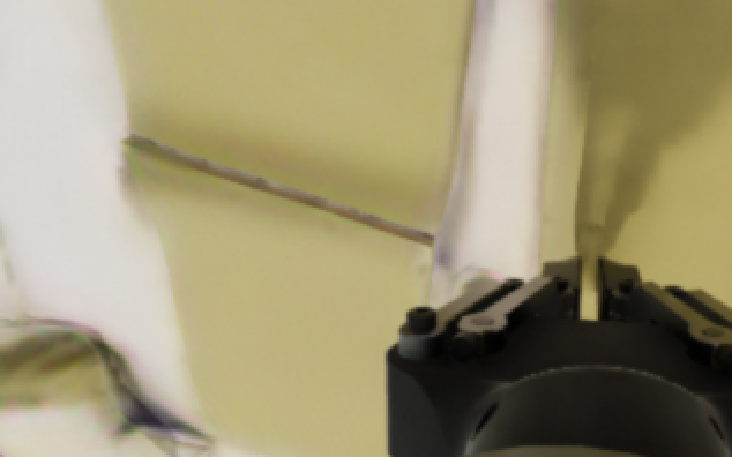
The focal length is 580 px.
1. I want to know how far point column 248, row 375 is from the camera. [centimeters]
52.4 cm
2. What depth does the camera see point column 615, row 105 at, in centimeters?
19.6 cm
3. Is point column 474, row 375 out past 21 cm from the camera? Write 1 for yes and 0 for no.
0
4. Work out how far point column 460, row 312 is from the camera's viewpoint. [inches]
5.4 in
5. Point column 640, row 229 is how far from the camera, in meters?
0.224 m
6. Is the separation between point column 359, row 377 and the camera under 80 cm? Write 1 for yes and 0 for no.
1
